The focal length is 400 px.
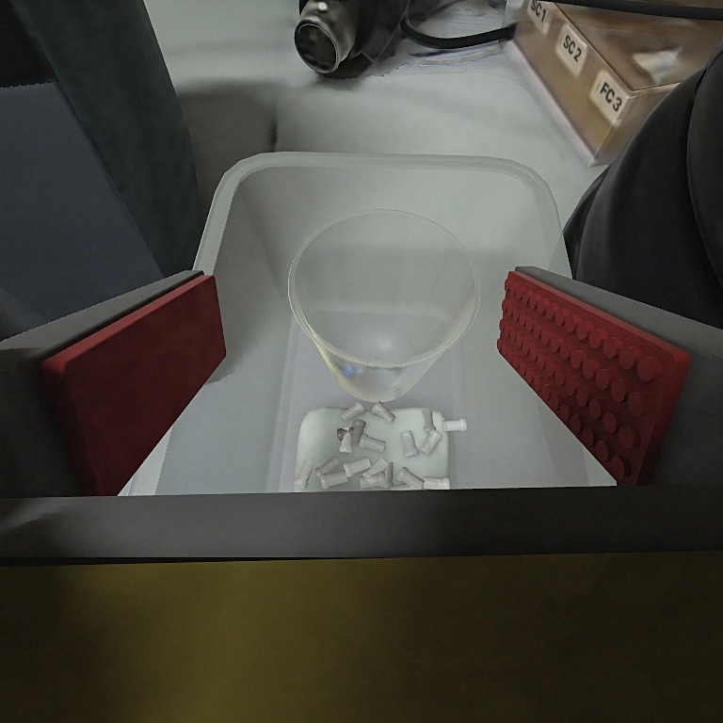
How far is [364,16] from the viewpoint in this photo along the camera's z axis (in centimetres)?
26.1

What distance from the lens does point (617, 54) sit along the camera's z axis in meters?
0.235

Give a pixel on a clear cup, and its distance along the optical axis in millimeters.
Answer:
[425,281], 168 millimeters

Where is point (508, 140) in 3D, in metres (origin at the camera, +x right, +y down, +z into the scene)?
(0.099, -0.148, 0.270)

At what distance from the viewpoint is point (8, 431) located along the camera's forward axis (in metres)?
0.043

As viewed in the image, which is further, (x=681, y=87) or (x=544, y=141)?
(x=544, y=141)

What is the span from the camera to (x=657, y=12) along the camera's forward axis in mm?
177

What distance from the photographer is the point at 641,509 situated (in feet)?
0.079

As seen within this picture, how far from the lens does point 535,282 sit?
0.085 m

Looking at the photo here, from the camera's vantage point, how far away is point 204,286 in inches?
3.60

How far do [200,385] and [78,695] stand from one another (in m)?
0.078

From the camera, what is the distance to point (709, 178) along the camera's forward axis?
106 mm

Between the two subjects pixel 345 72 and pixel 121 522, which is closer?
pixel 121 522

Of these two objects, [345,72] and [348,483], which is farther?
[345,72]

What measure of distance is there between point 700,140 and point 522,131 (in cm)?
18.8

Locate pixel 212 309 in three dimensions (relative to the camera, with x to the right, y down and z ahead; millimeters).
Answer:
(-36, -12, 96)

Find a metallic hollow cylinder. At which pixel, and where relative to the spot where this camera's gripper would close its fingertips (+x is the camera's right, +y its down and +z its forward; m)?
[330, 25], offset (-0.019, -0.197, 0.144)

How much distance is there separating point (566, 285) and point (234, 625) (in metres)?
0.081

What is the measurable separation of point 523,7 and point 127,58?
0.276 m
